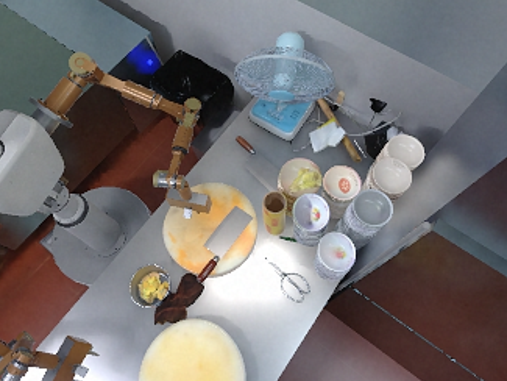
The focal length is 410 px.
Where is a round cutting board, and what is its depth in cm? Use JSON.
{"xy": [184, 241], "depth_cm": 160.4}
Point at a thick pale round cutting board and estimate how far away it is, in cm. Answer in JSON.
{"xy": [195, 355], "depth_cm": 144.1}
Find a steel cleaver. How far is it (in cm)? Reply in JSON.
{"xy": [225, 233], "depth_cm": 160.3}
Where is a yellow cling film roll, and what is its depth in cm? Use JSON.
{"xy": [275, 214], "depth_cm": 140.0}
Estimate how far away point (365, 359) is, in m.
2.20
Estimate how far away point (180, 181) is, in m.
1.32
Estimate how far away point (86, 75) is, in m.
1.43
